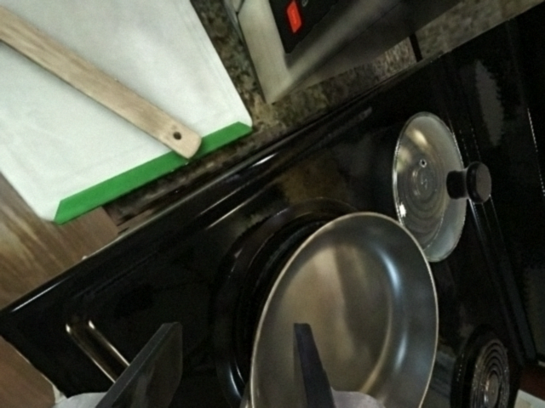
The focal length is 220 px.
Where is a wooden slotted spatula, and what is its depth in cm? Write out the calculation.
Pixel: (38, 45)
Endpoints: (86, 96), (103, 71)
Span in the image = √((103 − 86)² + (96 − 71)²) = 30 px
Actual span ≈ 2.4 cm
Distance from the camera = focal length × actual span / span in the image = 220 × 2.4 / 30 = 17.6 cm
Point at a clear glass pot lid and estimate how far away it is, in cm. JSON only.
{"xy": [423, 209], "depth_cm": 26.7}
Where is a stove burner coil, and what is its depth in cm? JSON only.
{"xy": [495, 386], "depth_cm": 42.5}
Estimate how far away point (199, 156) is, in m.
0.221
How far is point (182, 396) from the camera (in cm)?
16.4
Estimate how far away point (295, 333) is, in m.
0.075
